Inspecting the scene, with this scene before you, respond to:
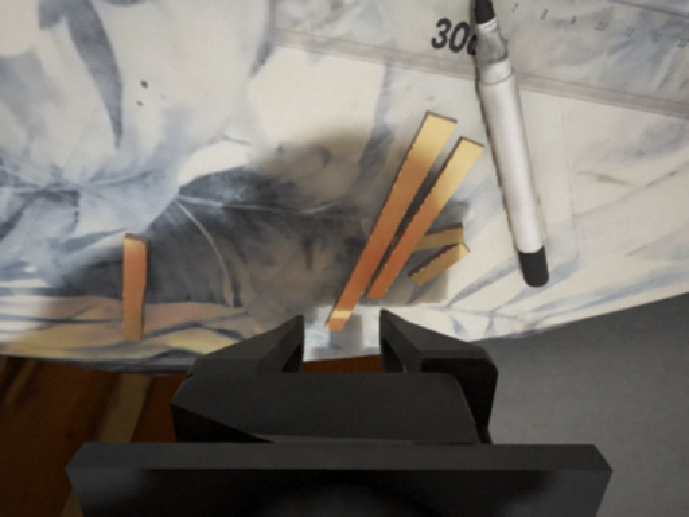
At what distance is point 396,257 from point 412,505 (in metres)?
0.125

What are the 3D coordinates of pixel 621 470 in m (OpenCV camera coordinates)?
(0.157, 0.120, 0.218)

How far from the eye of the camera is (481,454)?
2.94 inches

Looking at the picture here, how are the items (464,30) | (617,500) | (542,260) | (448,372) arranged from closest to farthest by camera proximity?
(448,372), (464,30), (542,260), (617,500)

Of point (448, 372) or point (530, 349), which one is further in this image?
point (530, 349)

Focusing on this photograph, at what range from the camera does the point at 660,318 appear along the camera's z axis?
0.262 m

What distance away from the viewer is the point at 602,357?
0.260 meters

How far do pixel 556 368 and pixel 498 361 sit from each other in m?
0.038

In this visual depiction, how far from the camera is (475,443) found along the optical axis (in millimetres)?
78

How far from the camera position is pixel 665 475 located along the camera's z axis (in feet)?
0.688

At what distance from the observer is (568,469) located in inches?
2.82

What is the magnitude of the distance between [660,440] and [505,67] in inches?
9.10

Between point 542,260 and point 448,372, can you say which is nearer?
point 448,372

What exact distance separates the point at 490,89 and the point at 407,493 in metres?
0.119

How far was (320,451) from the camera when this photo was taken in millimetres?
75

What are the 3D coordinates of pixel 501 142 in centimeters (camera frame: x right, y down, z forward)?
(5.7, -4.3, 14.1)

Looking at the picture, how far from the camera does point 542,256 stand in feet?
0.610
